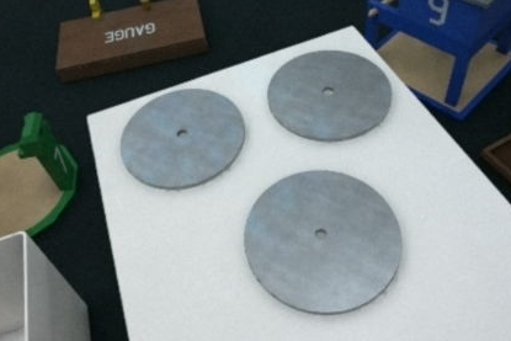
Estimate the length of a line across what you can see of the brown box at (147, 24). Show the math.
Actual size ≈ 21.6 cm
Opposite edges: (58, 44), (199, 13)
Size in pixels = √((199 - 58)² + (44 - 13)²) = 144 px
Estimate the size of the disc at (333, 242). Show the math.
Actual size ≈ 10.9 cm
Opposite edges: (243, 242), (401, 242)
Size in pixels = 401 - 243 = 158 px
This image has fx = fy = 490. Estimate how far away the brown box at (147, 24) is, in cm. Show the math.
Depth = focal length · actual size / size in pixels = 490 · 21.6 / 144 = 73.5 cm
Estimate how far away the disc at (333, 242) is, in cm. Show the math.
Depth = focal length · actual size / size in pixels = 490 · 10.9 / 158 = 33.8 cm
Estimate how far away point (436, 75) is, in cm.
63.3
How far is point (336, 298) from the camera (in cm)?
31.9
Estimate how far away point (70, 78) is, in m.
0.716
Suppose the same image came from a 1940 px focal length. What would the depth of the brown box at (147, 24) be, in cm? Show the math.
Depth = focal length · actual size / size in pixels = 1940 · 21.6 / 144 = 291.0 cm
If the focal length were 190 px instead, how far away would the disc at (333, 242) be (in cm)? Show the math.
Depth = focal length · actual size / size in pixels = 190 · 10.9 / 158 = 13.1 cm
